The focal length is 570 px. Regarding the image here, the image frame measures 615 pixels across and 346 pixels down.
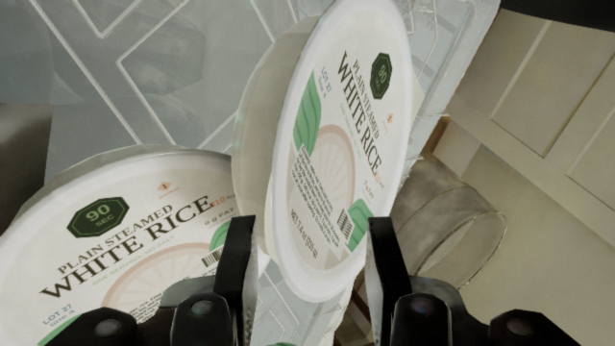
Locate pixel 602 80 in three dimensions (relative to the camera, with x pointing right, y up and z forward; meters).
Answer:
(0.943, 0.296, 1.805)

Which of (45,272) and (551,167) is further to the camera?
(551,167)

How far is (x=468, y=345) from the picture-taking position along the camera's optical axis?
0.383 feet

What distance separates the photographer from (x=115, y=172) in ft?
0.687

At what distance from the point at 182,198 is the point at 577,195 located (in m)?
1.898

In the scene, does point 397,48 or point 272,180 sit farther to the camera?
point 397,48

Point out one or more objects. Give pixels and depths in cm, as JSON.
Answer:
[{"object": "rice bowl", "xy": [322, 90], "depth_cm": 22.1}]

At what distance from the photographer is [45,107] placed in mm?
214

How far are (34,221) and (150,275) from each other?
7.2 centimetres

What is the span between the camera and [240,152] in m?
0.211

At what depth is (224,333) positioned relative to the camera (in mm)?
111

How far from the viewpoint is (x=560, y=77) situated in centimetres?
192.4

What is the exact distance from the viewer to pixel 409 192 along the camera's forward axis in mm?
1963

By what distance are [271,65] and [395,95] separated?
96mm

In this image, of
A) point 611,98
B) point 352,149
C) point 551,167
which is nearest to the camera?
point 352,149

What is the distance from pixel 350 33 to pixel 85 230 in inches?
5.22

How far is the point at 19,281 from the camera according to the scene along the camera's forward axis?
0.222 meters

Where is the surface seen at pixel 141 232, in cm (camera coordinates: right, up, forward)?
(-7.1, -2.5, 24.4)
